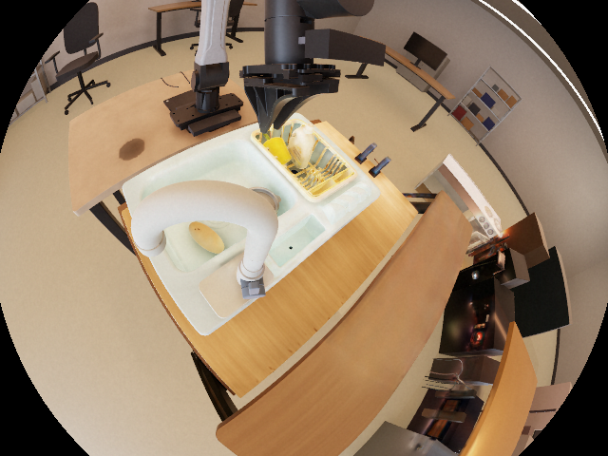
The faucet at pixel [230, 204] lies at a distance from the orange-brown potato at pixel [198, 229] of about 231 millimetres.
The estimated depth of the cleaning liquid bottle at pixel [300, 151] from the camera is 379 millimetres.
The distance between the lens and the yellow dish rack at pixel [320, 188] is 396 millimetres.
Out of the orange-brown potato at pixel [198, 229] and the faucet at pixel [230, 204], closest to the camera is the faucet.
